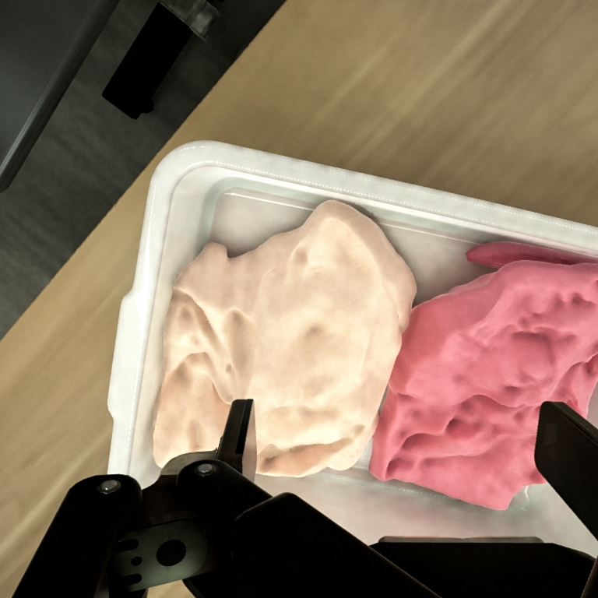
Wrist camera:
Expressed in the hand's own frame, the displacement to point (209,422) is 8.8 centimeters left, 8.3 centimeters down and 15.6 centimeters forward.
The end effector points straight at point (583,15) after shifting 16.7 centimeters right and 18.2 centimeters up.
For the fingertips to be even with point (525,176), the arm must advance 23.4 centimeters.
